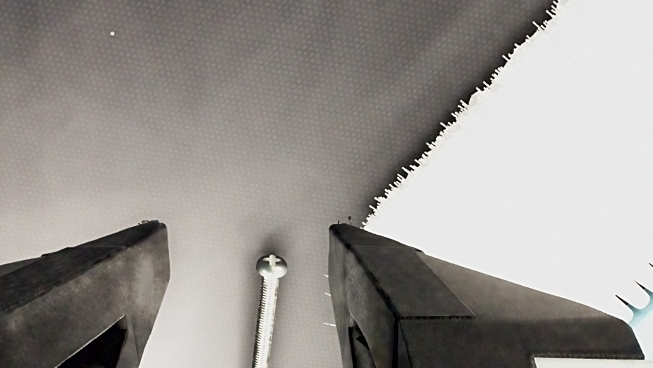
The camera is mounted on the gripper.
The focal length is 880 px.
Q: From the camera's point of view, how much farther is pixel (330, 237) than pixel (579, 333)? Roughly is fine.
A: Something like 7 cm.
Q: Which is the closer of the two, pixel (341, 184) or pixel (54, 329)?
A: Pixel (54, 329) is closer to the camera.
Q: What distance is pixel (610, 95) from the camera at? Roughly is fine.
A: About 18 cm.
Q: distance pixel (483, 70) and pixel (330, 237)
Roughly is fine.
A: Around 5 cm.
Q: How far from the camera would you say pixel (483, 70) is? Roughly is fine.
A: 19 cm, roughly.
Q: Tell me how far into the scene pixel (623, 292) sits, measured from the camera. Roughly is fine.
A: It's roughly 20 cm from the lens.
